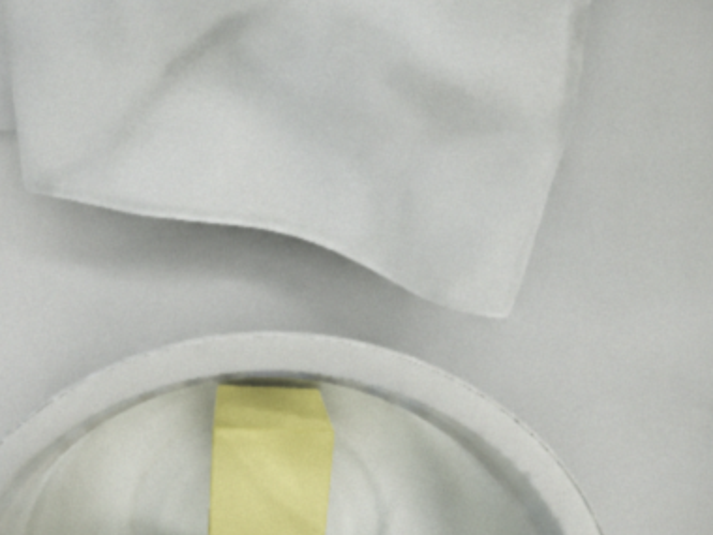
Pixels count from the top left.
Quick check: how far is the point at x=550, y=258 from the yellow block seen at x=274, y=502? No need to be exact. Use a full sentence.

From the point at x=550, y=258 to the yellow block seen at x=274, y=502 it is 10 centimetres.

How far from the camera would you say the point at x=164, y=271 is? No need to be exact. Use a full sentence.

The range from the camera to the point at x=164, y=271 is 17 centimetres.

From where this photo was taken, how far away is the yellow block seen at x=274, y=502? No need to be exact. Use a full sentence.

The z-distance from the camera to the yellow block seen at x=274, y=502 is 14 centimetres.

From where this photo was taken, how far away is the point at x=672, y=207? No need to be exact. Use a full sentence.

Along the camera's viewing axis, the point at x=672, y=207 is 19 centimetres out.

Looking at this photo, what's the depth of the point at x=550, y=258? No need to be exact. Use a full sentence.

The range from the camera to the point at x=550, y=258 is 19 centimetres.

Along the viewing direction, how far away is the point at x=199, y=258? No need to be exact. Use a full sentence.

Along the camera's viewing axis, the point at x=199, y=258 is 17 centimetres out.

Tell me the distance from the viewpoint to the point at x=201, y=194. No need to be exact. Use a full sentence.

The point at x=201, y=194 lies at roughly 14 centimetres from the camera.

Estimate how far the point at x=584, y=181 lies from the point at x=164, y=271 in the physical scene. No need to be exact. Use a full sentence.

distance from the point at x=164, y=271 to the point at x=584, y=181 is roughly 12 centimetres

